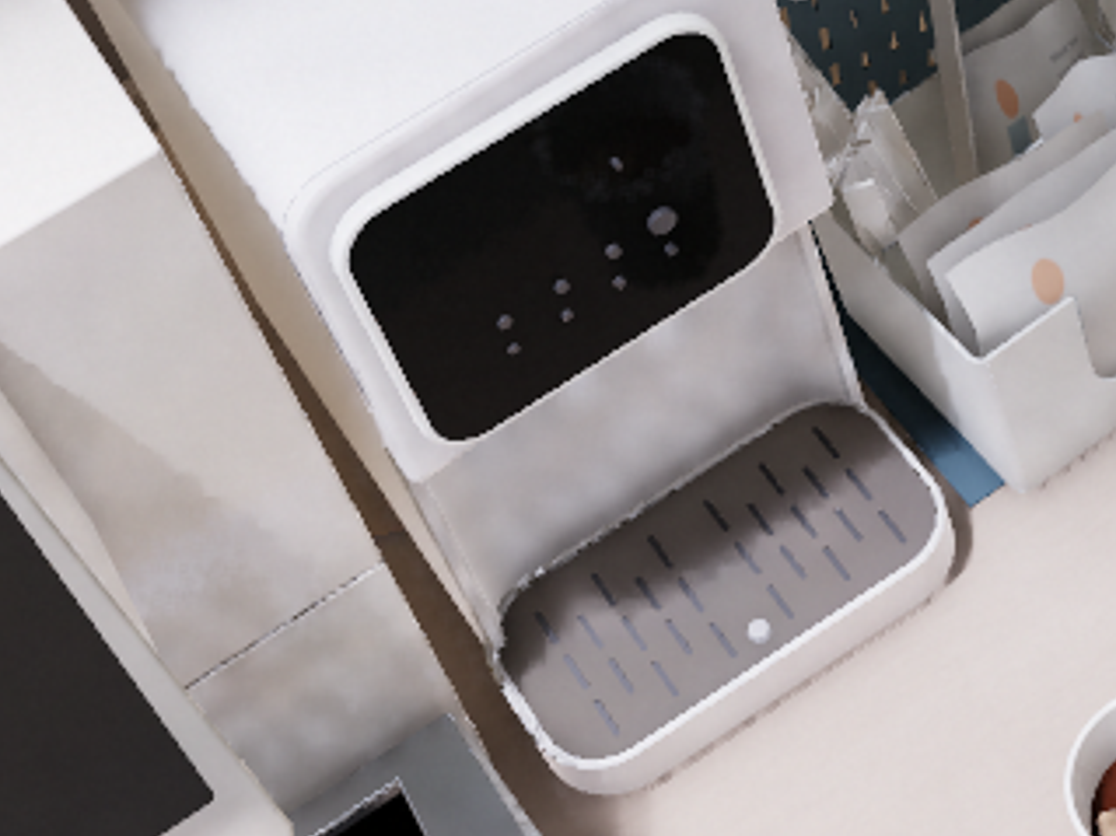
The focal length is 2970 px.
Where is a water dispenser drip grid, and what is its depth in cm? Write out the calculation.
Position in the image: (697, 533)
Edge pixels: (527, 702), (899, 454)
Apparent size = sqrt((899 - 527)**2 + (702 - 454)**2) = 447 px
Physical size ~ 17.9 cm
Depth = focal length * physical size / apparent size = 2970 * 17.9 / 447 = 118.9 cm
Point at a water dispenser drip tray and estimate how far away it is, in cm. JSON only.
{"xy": [914, 575], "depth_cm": 119.3}
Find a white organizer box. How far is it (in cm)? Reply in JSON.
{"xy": [1005, 414], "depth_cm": 118.8}
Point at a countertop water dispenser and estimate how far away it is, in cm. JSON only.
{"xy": [502, 22], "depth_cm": 97.2}
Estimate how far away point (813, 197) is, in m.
1.089
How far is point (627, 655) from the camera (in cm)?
118.5
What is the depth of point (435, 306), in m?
0.992
